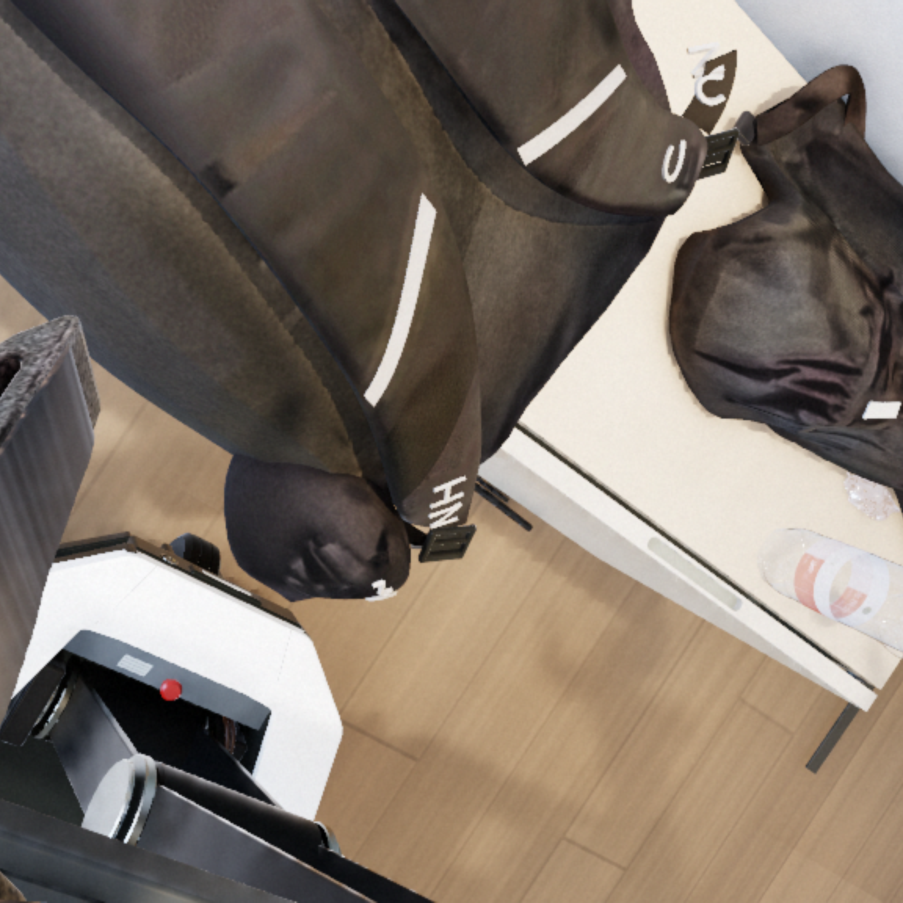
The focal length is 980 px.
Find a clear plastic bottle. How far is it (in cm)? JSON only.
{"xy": [902, 601], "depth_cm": 69.5}
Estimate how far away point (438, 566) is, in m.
1.463
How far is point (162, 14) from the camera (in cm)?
34.0
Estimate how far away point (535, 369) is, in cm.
57.8
